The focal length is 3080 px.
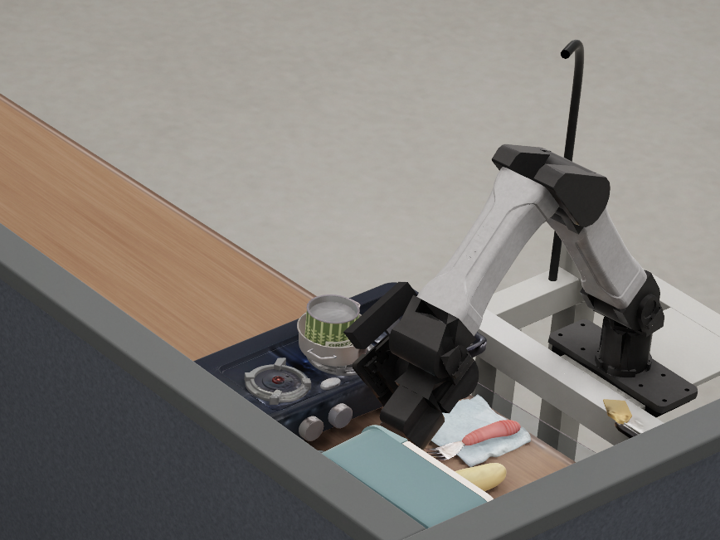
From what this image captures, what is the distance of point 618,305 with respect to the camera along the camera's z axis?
367.6 centimetres

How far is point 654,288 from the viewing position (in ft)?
12.184

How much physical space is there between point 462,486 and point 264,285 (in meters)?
0.685

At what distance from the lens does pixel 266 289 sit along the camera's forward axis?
12.837ft

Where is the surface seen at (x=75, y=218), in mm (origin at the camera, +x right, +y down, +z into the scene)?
(-372, -67, 4026)

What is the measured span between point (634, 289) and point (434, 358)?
38.8cm

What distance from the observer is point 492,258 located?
341.6 cm

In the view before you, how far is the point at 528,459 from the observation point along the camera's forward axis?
3.632 meters

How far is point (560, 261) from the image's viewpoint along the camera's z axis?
4081 millimetres

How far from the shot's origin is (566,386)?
3.769 m

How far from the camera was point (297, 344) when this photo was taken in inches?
146.79

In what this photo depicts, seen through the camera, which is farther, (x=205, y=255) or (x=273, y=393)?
(x=205, y=255)

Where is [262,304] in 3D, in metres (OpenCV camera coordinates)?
(-0.123, 0.043, 3.882)

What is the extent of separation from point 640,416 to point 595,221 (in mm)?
319

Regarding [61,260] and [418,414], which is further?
[61,260]

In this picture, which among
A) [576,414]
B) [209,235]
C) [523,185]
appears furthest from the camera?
[209,235]

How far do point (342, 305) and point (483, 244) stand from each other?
33.3 cm
